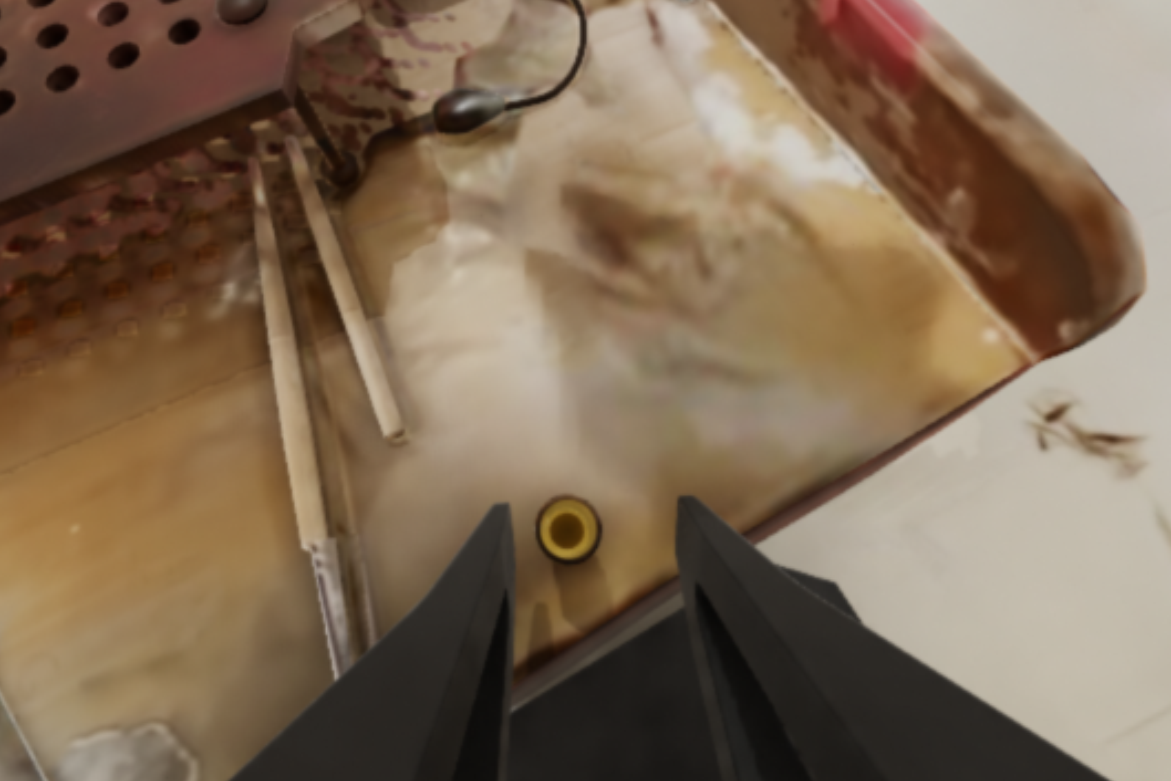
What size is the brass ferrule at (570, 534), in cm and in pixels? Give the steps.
True size: about 1.3 cm
Edge pixels: (552, 498), (584, 561)
Size in the image = sqrt((584 - 552)^2 + (561 - 498)^2) = 71 px
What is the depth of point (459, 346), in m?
0.166
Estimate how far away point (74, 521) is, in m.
0.152
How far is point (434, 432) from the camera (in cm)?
15.8
